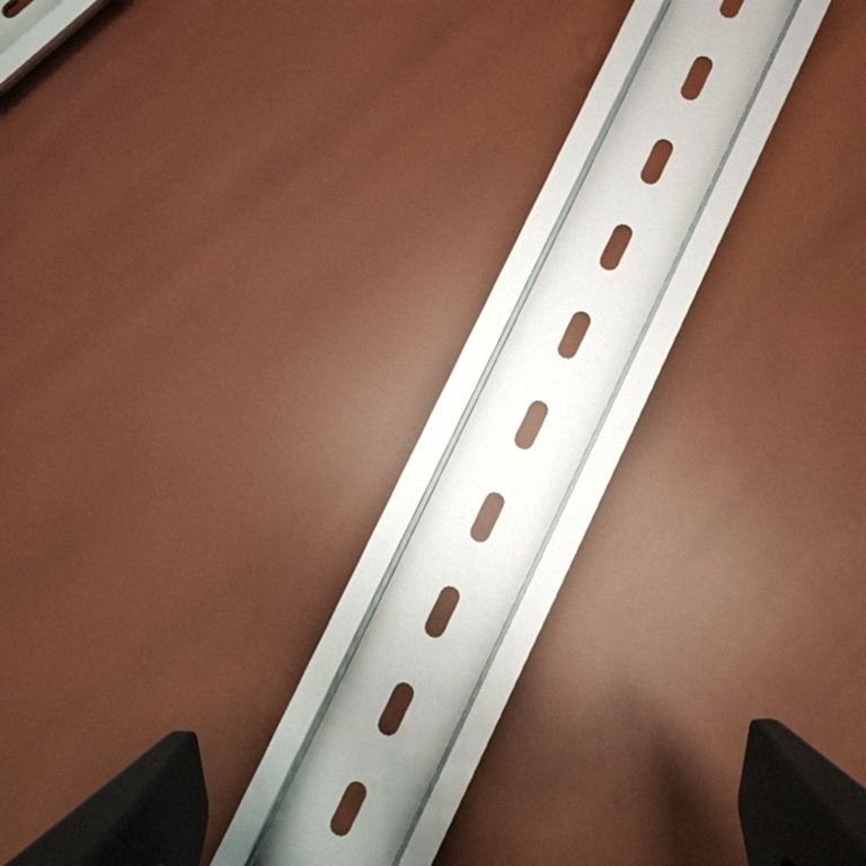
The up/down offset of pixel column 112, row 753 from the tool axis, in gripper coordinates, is 47 mm down.
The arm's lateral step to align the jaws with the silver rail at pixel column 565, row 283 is 18 mm to the right.
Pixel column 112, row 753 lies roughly 94 mm from the fingertips.
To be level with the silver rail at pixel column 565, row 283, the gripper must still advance 96 mm.
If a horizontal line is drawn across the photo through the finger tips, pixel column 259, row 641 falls above it.
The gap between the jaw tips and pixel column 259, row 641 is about 76 mm.
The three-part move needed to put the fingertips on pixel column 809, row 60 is 67 mm to the right, 72 mm up and 122 mm forward.
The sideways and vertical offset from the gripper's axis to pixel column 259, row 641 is 40 mm to the left and 28 mm down.
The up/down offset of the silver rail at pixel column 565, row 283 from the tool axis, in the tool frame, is 32 mm up.
